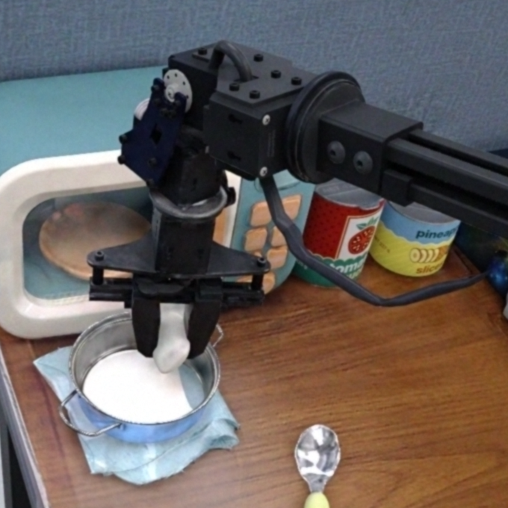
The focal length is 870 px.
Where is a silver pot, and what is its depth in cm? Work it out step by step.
Pixel: (104, 370)
Opposite edges: (68, 368), (217, 388)
Apparent size = sqrt((217 - 68)^2 + (388 - 368)^2) = 150 px
Real size: about 9.8 cm
Depth = focal length * real size / apparent size = 870 * 9.8 / 150 = 56.8 cm
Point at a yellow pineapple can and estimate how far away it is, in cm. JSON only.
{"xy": [405, 251], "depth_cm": 70.8}
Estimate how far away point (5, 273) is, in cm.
57.5
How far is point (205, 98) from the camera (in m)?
0.39
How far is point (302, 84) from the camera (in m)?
0.36
